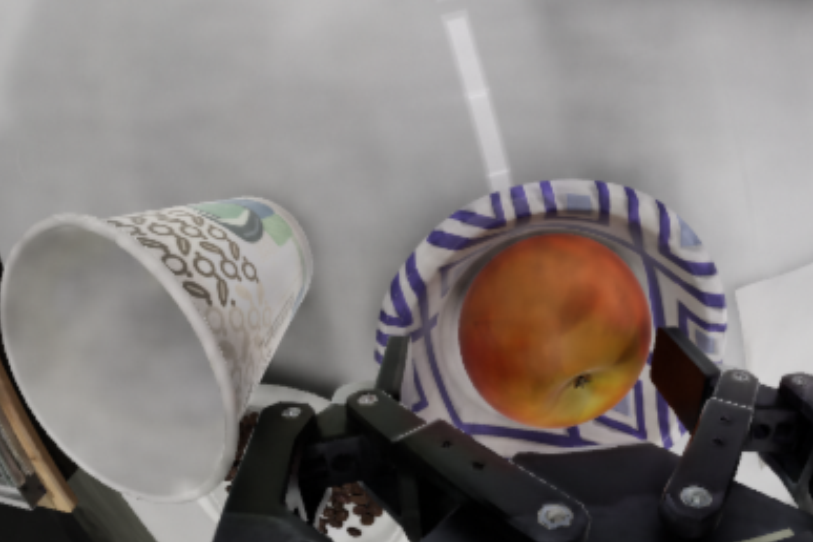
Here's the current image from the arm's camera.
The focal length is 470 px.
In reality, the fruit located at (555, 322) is 7 cm wide.
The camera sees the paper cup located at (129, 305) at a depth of 15 cm.
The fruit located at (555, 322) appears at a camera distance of 14 cm.
